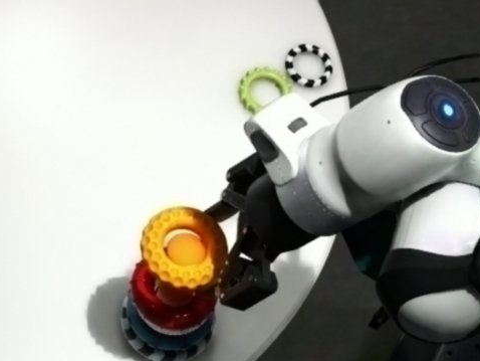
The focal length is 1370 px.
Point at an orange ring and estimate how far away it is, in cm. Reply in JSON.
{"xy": [193, 219], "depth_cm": 135.5}
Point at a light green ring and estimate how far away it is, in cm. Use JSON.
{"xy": [260, 72], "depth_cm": 166.8}
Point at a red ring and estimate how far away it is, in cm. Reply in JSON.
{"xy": [194, 318], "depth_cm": 142.2}
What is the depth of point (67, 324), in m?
1.514
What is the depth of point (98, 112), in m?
1.623
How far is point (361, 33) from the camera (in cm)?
302.6
